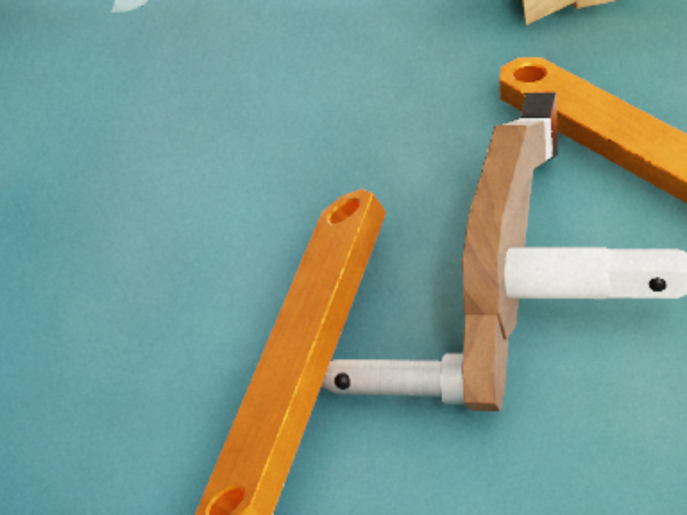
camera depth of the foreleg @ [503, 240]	370 mm.
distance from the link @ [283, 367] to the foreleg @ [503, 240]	50 mm.
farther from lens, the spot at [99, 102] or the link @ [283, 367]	The spot at [99, 102].
